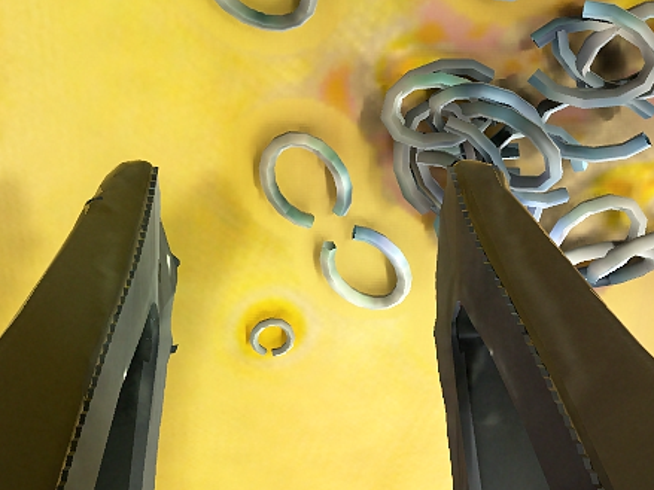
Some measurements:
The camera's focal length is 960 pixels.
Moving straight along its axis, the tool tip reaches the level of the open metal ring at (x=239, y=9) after 4.4 cm.
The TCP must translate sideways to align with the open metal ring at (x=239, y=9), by 0.8 cm to the left.
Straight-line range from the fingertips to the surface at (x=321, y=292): 7.4 cm.
